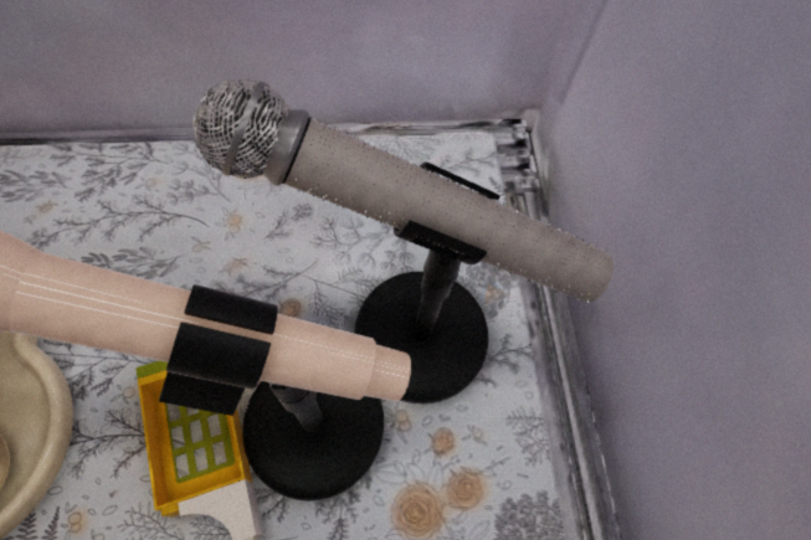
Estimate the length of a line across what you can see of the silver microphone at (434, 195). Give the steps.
Actual size ~ 23.0 cm
Endpoints: (195, 111), (612, 258)
Apparent size = sqrt((612 - 195)**2 + (258 - 111)**2) = 442 px
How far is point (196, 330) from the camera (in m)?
0.252
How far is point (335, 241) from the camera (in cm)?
55.7
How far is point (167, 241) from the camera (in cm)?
54.6
